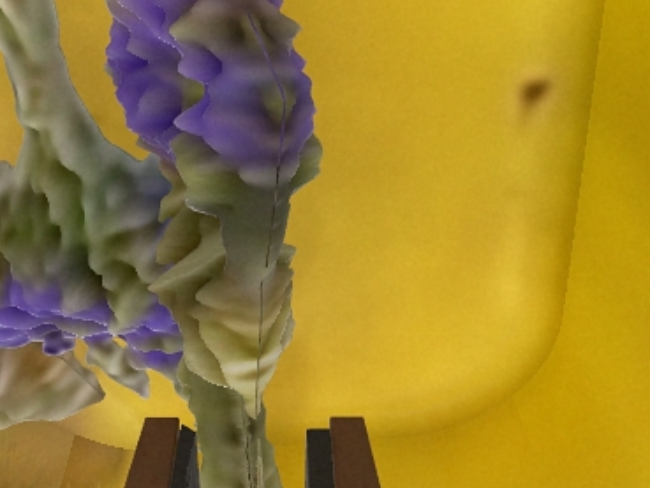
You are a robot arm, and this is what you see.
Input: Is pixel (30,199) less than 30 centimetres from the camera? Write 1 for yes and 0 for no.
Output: 1
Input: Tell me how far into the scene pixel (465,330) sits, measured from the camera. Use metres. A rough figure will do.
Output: 0.23 metres
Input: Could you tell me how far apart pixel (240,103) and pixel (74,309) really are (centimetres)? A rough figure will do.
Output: 5 centimetres
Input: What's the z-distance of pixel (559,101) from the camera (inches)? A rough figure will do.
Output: 7 inches
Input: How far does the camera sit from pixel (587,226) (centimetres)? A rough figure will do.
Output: 20 centimetres
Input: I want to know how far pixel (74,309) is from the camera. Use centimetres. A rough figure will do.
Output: 17 centimetres
